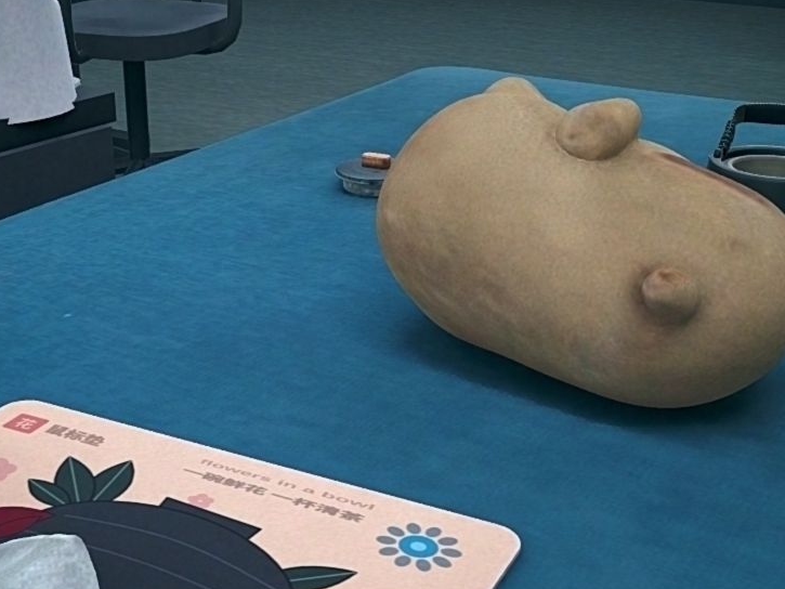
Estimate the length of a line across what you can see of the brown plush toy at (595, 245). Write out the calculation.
Real span ≈ 12.4 cm
Endpoints: (543, 373), (640, 138)
Span in pixels = √((640 - 543)² + (373 - 138)²) = 254 px
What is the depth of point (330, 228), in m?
0.848
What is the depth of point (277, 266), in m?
0.784
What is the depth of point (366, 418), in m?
0.599
